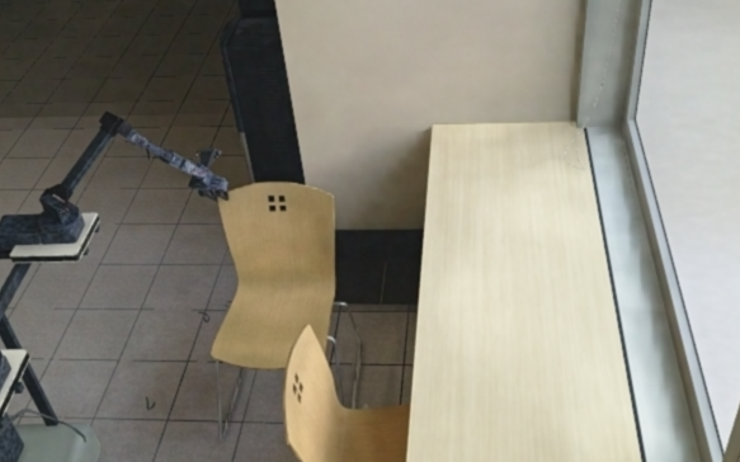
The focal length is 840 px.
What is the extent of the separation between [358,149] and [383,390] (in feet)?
3.247

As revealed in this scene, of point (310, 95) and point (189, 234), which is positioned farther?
point (189, 234)

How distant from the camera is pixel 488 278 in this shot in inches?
104.47

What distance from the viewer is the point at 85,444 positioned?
298.9cm

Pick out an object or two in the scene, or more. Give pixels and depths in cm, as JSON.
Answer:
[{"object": "wooden chair", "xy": [264, 240], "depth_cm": 308.9}]

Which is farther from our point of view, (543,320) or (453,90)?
(453,90)

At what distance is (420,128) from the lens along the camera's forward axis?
133.53 inches

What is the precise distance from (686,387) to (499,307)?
0.581 metres

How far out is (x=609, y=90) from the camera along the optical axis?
314.6cm

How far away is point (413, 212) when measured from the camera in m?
3.674

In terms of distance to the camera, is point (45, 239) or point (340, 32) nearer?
point (45, 239)

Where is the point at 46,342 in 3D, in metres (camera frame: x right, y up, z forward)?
(-1.401, -0.481, 3.650)

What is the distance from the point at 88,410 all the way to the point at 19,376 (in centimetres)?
127.1

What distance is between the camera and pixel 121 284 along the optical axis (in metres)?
3.896

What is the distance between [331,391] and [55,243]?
94.2cm

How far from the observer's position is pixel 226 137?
4796 millimetres

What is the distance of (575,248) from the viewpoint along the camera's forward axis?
2728 mm

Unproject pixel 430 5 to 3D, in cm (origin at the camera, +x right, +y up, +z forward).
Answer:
(22.2, 81.9, 304.8)
